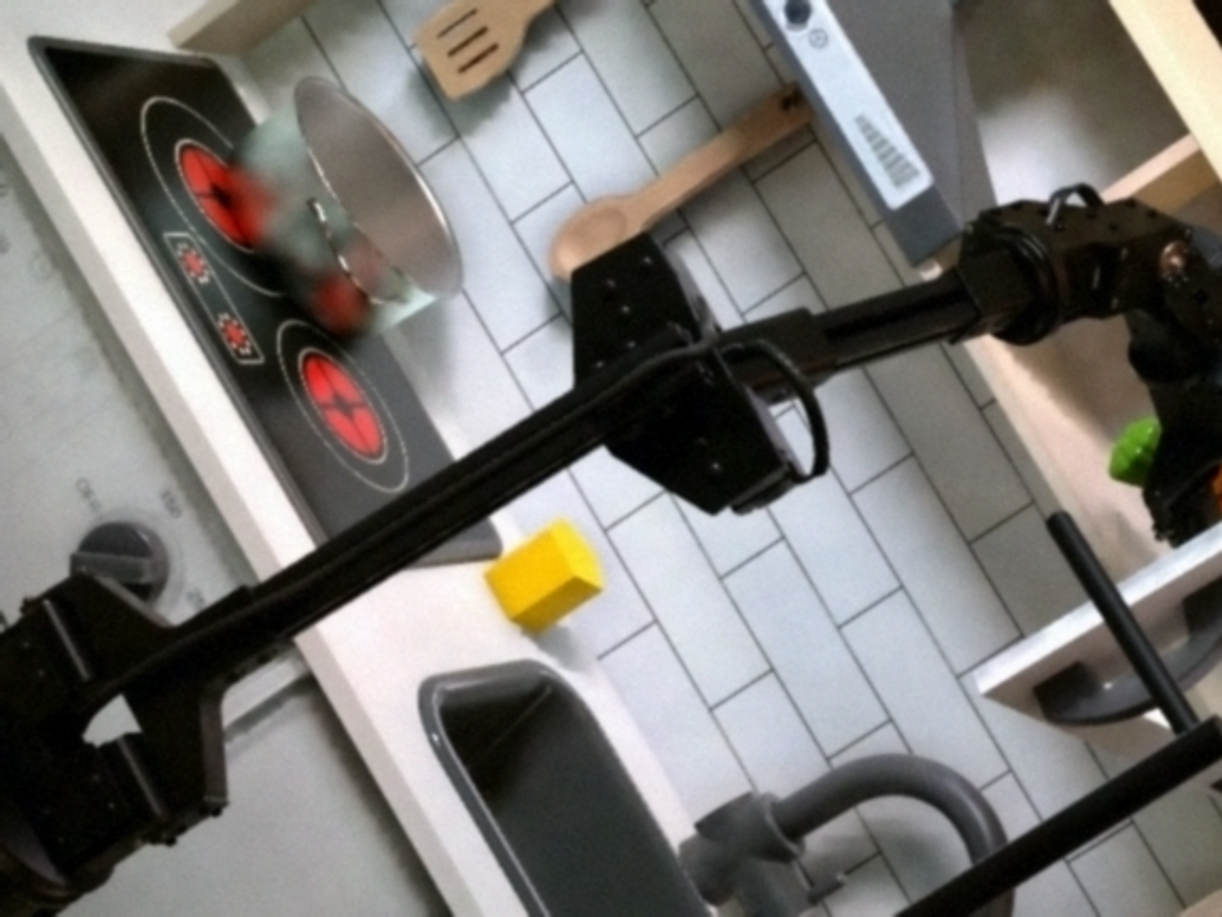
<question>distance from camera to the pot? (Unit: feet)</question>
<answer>Approximately 6.8 feet.</answer>
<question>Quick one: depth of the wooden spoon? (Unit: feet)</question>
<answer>Roughly 7.0 feet from the viewpoint.</answer>
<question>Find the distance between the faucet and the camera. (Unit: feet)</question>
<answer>About 6.8 feet.</answer>
